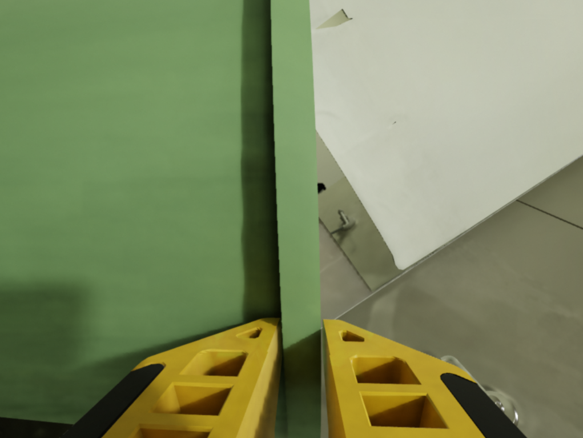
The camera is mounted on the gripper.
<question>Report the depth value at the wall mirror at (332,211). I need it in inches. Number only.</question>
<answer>21.7</answer>
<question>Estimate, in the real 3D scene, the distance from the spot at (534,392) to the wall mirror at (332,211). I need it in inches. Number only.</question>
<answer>13.7</answer>
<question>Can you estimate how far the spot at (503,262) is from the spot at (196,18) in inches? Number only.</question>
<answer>23.3</answer>
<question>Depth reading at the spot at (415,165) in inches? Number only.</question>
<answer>21.3</answer>
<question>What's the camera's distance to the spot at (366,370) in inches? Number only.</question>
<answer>2.8</answer>
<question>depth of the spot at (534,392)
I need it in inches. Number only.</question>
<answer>15.4</answer>
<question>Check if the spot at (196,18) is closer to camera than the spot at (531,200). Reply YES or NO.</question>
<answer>YES</answer>
